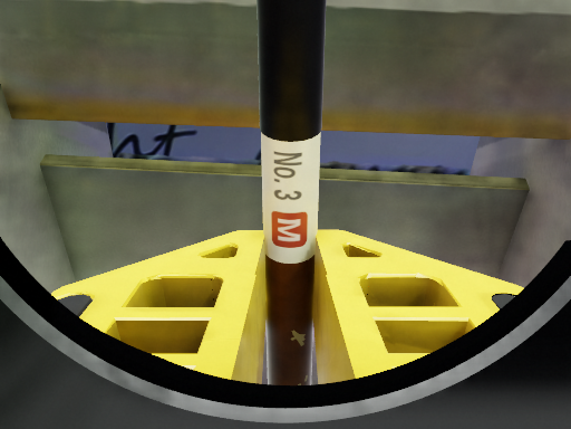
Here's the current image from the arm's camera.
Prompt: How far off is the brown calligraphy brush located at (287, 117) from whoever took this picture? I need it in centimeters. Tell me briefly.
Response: Maybe 8.3cm.

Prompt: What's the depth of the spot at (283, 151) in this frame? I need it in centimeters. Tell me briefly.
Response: 8.6cm or so.

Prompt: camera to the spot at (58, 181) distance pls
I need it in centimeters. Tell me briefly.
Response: 38.8cm.

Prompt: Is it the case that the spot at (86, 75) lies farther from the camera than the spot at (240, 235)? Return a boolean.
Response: true

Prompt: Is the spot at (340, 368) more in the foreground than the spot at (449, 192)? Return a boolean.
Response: true

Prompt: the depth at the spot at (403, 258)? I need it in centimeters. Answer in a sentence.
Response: It's 8.7cm away.

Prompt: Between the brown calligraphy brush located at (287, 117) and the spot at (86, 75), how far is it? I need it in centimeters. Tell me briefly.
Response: approx 26.4cm

